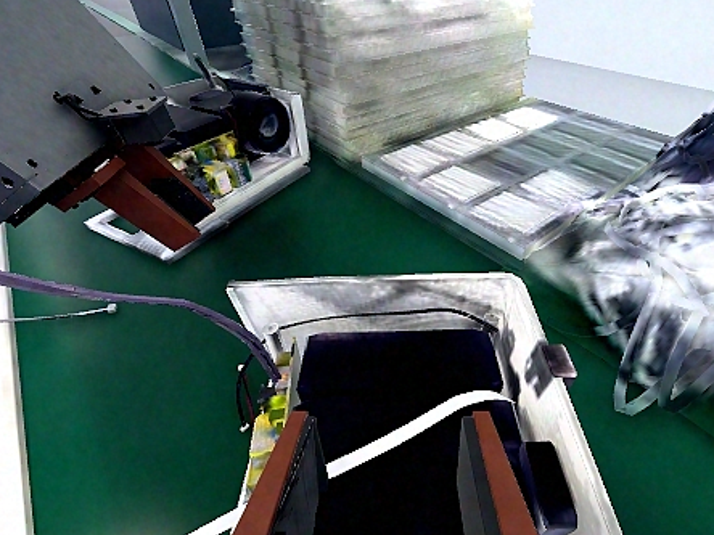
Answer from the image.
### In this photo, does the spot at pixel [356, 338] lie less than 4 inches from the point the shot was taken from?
no

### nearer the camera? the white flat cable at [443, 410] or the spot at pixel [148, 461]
the white flat cable at [443, 410]

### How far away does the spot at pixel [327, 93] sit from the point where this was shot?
22.1 inches

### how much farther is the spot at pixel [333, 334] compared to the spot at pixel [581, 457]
3.9 inches

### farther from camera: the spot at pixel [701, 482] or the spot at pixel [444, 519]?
the spot at pixel [701, 482]

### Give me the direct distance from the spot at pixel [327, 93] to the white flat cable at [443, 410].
20.6 inches

